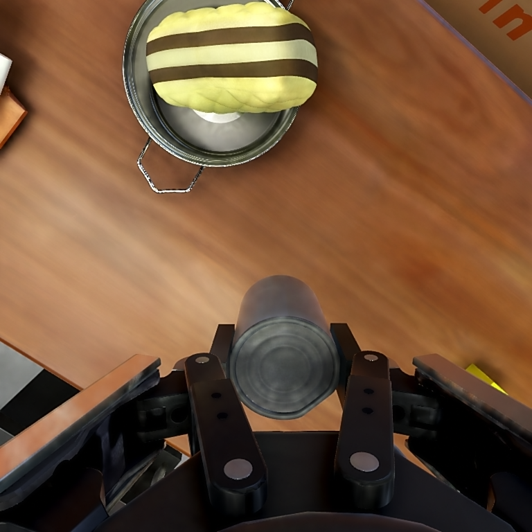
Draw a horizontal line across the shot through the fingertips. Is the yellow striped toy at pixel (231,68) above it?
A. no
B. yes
B. yes
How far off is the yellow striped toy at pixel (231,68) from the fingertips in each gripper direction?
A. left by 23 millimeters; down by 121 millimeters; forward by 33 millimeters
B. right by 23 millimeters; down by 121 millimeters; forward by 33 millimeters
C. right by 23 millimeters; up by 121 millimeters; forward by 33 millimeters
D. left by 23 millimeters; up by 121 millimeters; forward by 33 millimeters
D. left by 23 millimeters; up by 121 millimeters; forward by 33 millimeters
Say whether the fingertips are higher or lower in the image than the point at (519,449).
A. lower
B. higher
B. higher
